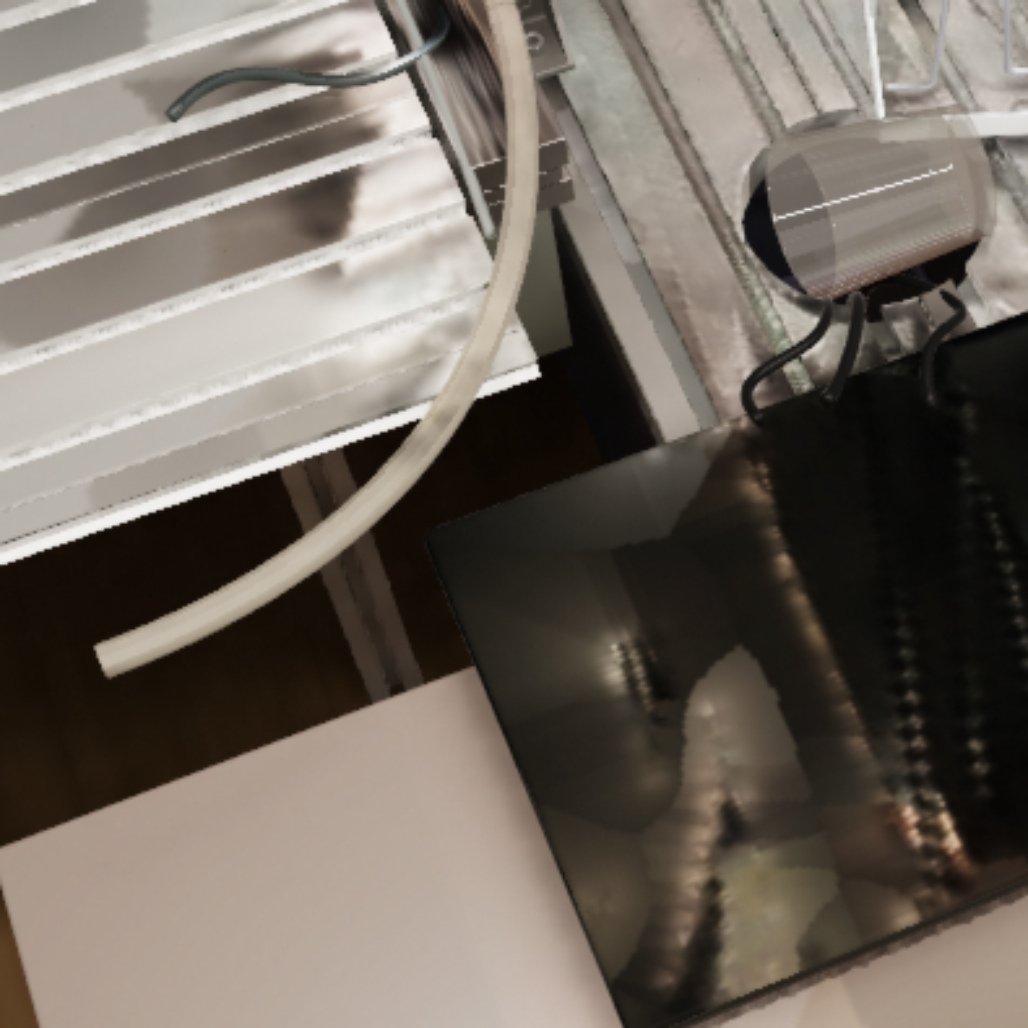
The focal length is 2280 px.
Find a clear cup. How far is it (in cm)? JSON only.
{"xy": [854, 204], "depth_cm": 90.8}
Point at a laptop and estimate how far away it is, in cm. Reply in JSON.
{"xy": [649, 636], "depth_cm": 84.4}
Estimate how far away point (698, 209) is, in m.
0.950
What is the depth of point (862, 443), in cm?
88.2
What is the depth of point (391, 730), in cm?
85.6
